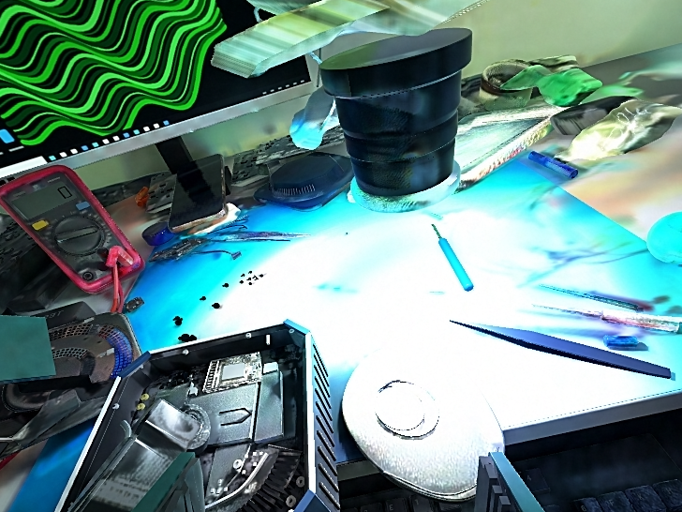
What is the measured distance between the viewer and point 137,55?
1.444ft

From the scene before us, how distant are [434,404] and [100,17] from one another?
1.704ft

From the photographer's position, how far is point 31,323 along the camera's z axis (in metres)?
0.135

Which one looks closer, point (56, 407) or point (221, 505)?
point (221, 505)

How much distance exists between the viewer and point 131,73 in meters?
0.446

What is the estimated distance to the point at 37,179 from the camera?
0.373 metres

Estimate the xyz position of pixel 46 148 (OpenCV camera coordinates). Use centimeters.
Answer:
(-35.6, -12.5, 44.8)

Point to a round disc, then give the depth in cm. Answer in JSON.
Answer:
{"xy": [432, 456], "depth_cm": 16.4}

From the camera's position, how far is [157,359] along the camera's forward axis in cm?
22.1

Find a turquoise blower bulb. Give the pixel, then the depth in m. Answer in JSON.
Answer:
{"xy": [665, 234], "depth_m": 0.226}

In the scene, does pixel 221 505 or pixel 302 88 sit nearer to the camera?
pixel 221 505

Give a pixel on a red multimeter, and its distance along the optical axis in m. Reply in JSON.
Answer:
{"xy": [82, 258], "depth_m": 0.370}

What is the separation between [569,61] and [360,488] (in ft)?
2.323

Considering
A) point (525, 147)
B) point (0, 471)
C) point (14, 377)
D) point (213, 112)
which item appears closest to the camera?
point (14, 377)

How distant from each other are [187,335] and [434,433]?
21.9 cm

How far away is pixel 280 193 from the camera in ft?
1.538

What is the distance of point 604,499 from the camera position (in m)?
0.245

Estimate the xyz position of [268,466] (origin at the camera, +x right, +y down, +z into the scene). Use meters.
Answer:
(-0.034, 0.102, 0.154)

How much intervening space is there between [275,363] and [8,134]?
0.457m

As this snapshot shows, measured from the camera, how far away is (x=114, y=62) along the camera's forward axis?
0.436 meters

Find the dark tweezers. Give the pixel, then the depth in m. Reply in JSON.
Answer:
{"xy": [553, 345], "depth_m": 0.200}
